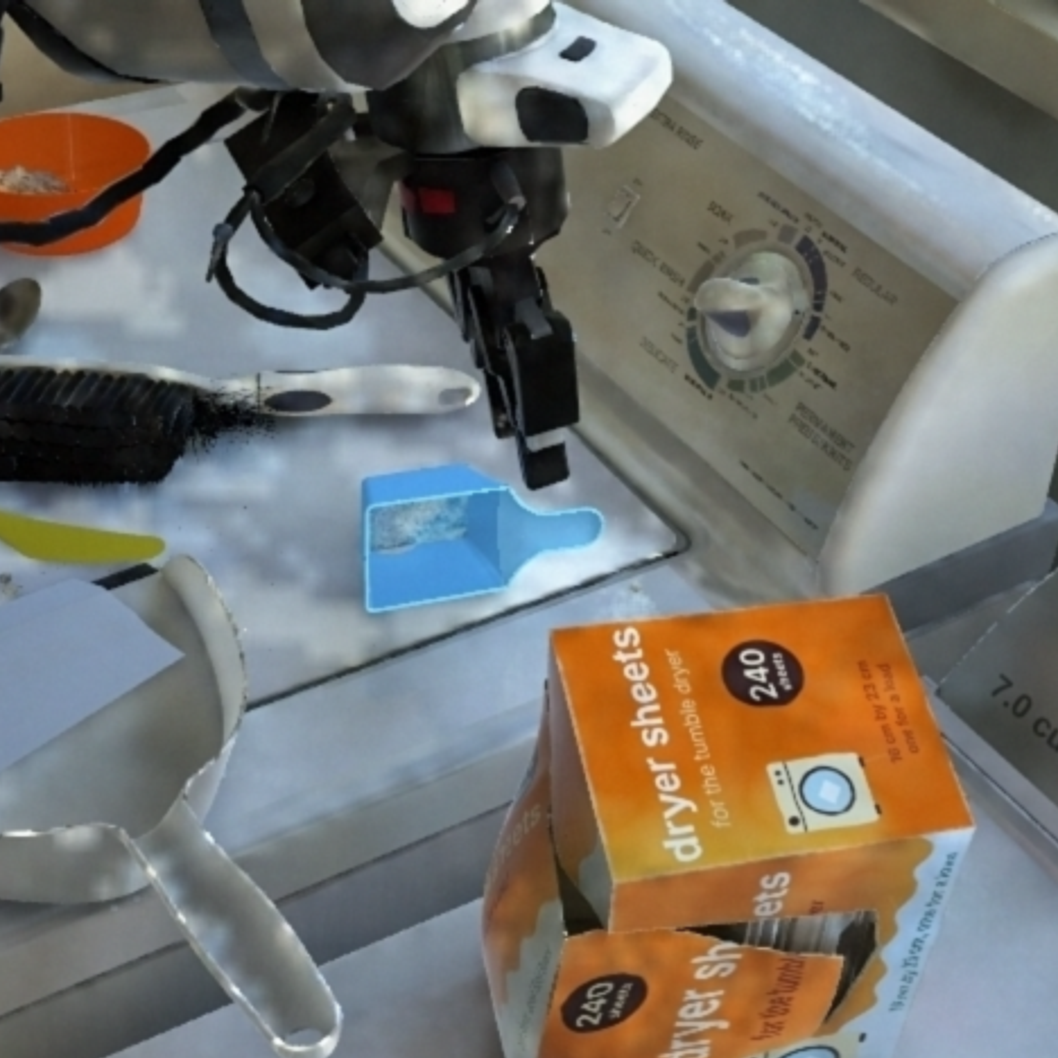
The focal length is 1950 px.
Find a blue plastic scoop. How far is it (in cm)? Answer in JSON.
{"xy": [457, 559], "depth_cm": 99.6}
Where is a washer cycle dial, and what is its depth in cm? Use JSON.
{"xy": [747, 301], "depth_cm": 99.1}
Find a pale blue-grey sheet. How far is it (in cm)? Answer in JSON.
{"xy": [21, 688], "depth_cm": 88.8}
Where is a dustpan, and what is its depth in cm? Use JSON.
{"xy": [152, 760], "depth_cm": 86.1}
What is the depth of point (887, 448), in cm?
94.0
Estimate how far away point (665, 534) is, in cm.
103.1
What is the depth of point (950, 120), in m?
1.27
